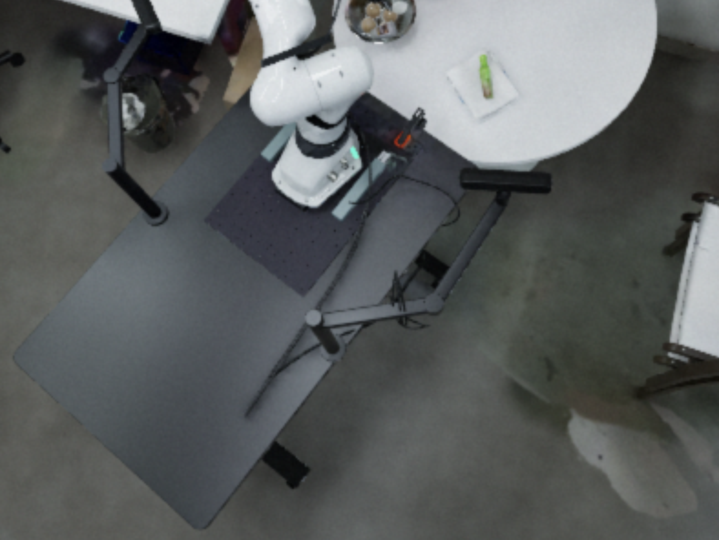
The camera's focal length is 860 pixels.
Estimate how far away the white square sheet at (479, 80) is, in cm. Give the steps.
Real size ≈ 17.5 cm
Opposite edges: (466, 60), (500, 112)
Size in the image = √((500 - 466)² + (112 - 60)²) = 62 px
Depth = focal length × real size / size in the image = 860 × 17.5 / 62 = 242.7 cm
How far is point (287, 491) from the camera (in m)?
2.743
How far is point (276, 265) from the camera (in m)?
2.003
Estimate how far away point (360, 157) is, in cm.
208.4
